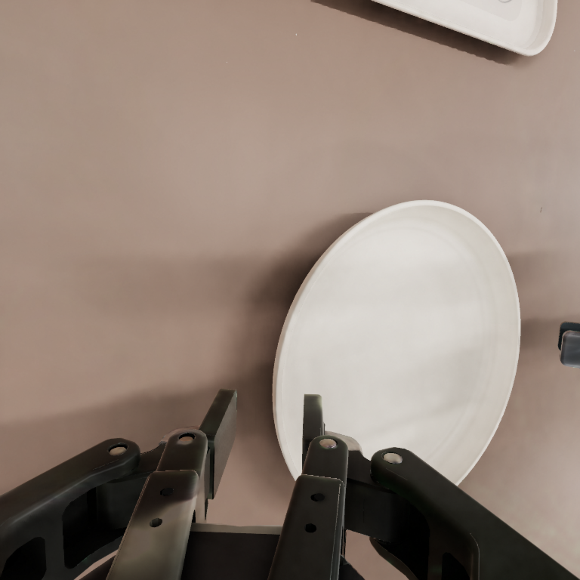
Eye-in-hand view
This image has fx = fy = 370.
### How far away does point (161, 94) sit from the point where this was shot?
about 167 mm

### What's the camera depth reading for point (479, 330)?
about 279 mm

### Is point (449, 458) nearer to the camera than point (254, 549), or the other way round?
point (254, 549)

### Judging by depth only, is point (292, 570) nearer to the viewer than point (141, 26)?
yes

### What's the distance from my viewpoint to point (109, 183)?
about 161 mm

### What's the distance between point (141, 26) and point (161, 94)?
about 27 mm

